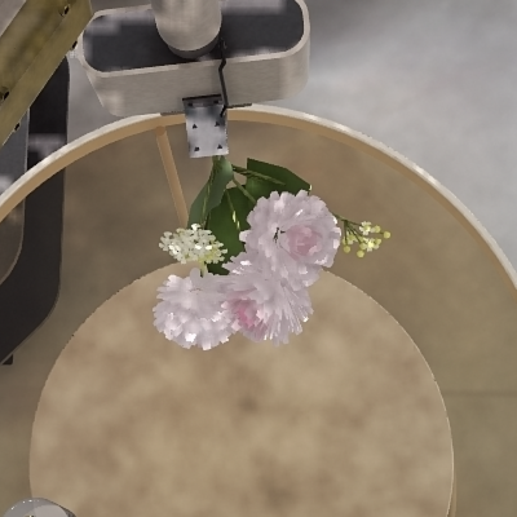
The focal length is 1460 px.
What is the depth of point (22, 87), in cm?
80.0
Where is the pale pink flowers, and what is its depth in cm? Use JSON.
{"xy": [250, 235], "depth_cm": 102.6}
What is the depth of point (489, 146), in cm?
183.5
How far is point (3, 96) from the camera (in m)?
0.79
